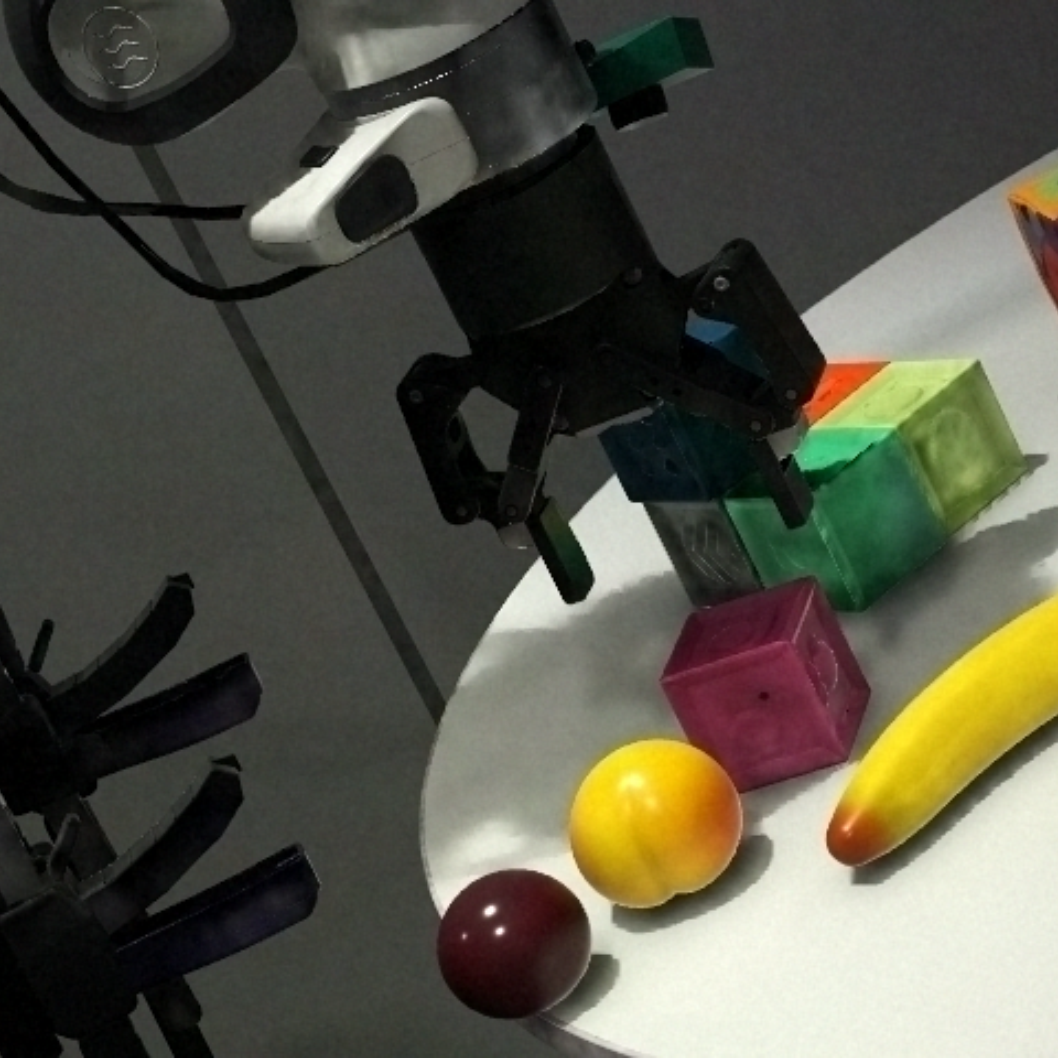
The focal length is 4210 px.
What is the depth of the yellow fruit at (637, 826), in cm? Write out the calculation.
Physical size ~ 6.1 cm
Edges: (573, 851), (735, 790)
Size in the image = sqrt((735 - 573)**2 + (851 - 790)**2) = 173 px
Distance from the camera = focal length * physical size / size in the image = 4210 * 6.1 / 173 = 148.4 cm
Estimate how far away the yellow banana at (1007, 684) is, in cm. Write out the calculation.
Physical size ~ 3.5 cm
Edges: (980, 643), (1036, 727)
Size in the image = sqrt((1036 - 980)**2 + (727 - 643)**2) = 101 px
Distance from the camera = focal length * physical size / size in the image = 4210 * 3.5 / 101 = 145.9 cm
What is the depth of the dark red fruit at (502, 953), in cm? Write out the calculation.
Physical size ~ 5.4 cm
Edges: (458, 998), (568, 888)
Size in the image = sqrt((568 - 458)**2 + (998 - 888)**2) = 156 px
Distance from the camera = focal length * physical size / size in the image = 4210 * 5.4 / 156 = 145.7 cm
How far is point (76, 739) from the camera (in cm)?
172.3
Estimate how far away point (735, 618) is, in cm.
157.1
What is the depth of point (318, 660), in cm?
265.3
